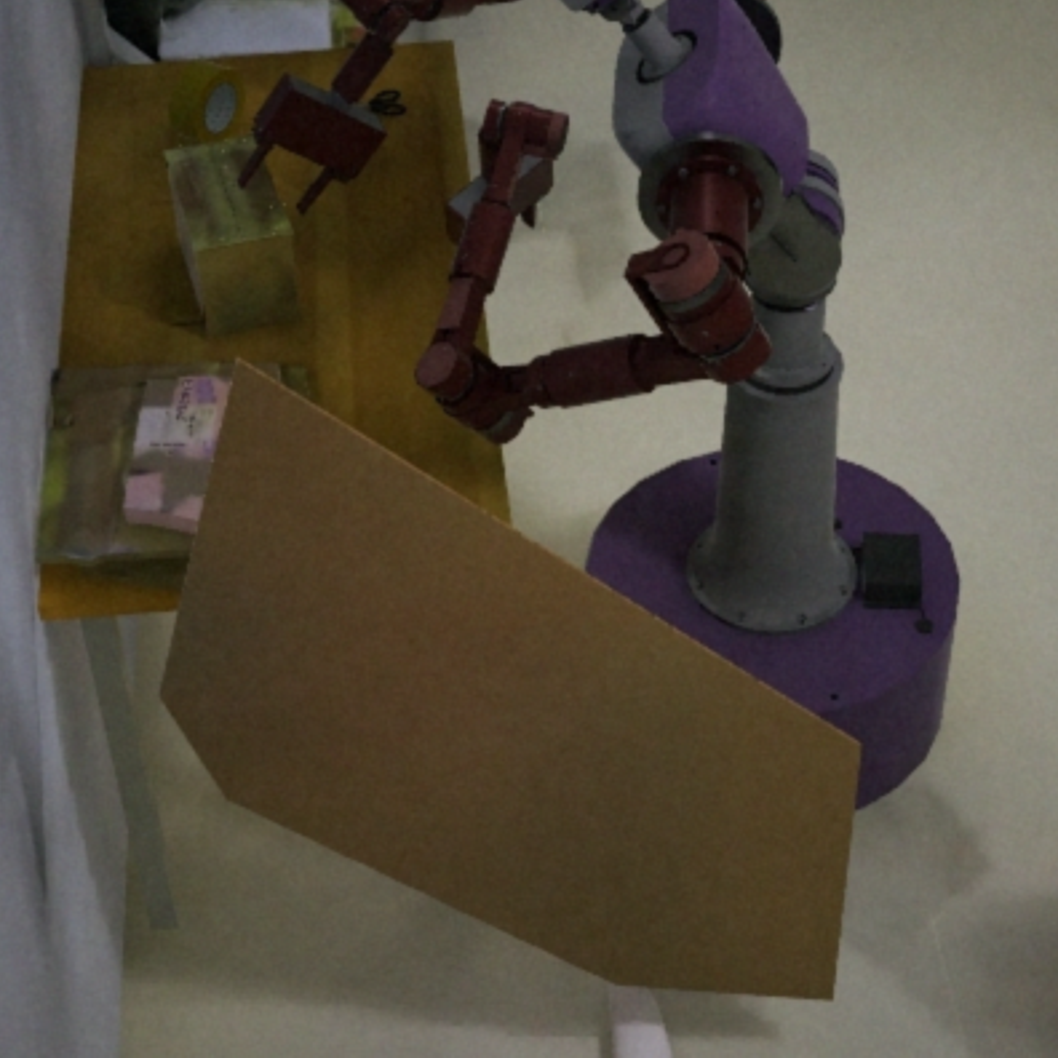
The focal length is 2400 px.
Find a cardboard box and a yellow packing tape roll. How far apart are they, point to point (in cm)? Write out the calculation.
Cardboard box: pixel (239, 255), depth: about 327.9 cm
Yellow packing tape roll: pixel (207, 102), depth: about 362.2 cm
Difference in the image plane: about 28.1 cm
Depth difference = 362.2 - 327.9 = 34.3 cm
Straight-line distance = sqrt(difference in the image plane^2 + depth difference^2) = sqrt(28.1^2 + 34.3^2) = 44.3 cm
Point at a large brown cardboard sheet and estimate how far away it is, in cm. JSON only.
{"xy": [428, 690], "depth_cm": 296.3}
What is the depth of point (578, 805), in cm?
306.9
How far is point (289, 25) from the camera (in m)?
4.027
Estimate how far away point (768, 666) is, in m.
3.456
